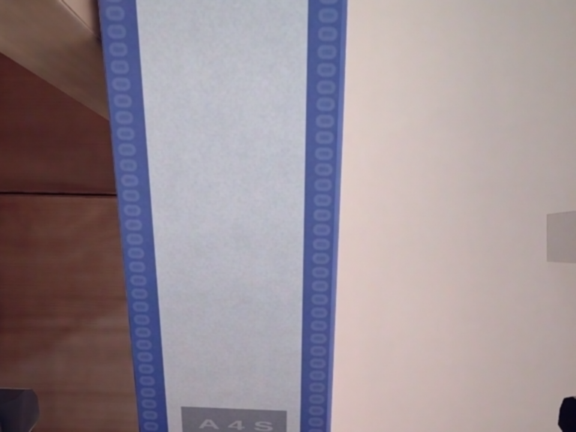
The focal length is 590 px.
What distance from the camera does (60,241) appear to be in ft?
2.182

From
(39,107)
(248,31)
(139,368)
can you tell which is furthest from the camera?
(39,107)

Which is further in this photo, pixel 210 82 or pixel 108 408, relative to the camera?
pixel 108 408

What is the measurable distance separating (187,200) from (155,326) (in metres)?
0.024

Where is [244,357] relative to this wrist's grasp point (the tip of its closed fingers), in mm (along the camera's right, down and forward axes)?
(-9, -8, 11)

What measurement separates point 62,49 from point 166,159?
2.4cm

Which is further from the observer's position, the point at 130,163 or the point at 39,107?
the point at 39,107

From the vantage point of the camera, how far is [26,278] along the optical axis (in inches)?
26.52

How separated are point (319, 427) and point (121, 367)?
63.0cm

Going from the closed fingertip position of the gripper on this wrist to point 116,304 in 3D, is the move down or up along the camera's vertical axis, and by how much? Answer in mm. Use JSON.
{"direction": "down", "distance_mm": 69}

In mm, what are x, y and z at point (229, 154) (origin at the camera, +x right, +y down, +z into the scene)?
(-9, -9, 89)

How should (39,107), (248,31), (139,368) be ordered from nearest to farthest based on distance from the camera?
(248,31) < (139,368) < (39,107)

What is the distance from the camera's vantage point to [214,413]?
0.105m

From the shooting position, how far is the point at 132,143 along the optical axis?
0.292 feet

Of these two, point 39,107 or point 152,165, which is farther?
point 39,107

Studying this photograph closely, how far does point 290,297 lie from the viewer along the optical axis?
0.317 ft

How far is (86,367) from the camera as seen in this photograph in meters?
0.688

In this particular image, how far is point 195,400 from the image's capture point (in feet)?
0.343

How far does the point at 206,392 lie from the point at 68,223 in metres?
0.604

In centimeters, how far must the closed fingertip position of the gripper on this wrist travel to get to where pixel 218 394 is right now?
2.0

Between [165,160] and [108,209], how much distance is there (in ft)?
1.956

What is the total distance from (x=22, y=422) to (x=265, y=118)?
5.5 cm

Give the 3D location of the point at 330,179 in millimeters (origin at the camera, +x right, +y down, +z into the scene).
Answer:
(6, -6, 89)

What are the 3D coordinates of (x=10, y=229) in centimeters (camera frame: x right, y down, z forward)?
(-31.3, 1.6, 66.5)

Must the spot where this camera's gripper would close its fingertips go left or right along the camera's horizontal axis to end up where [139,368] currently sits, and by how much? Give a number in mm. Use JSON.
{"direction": "left", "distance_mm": 27}

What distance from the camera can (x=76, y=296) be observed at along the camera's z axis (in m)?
0.675

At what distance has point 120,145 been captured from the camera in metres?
0.089
